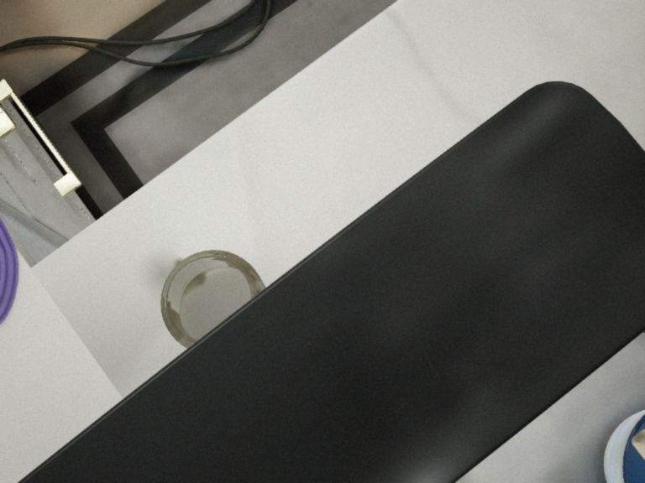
(1) Depth estimate for the point at 119,158, please. (in inches) Return JSON.
Solution: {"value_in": 73.9}
(2) the point at 243,239 further than 70 inches from cam
Return JSON.
Solution: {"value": false}
(3) Estimate how far from the lens the point at 107,262 is. (in inches) Return JSON.
Solution: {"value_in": 35.8}
(4) Looking at this photo, is the point at 569,447 or the point at 372,429 farther from where the picture was taken? Return JSON.
Solution: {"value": "point at 569,447"}
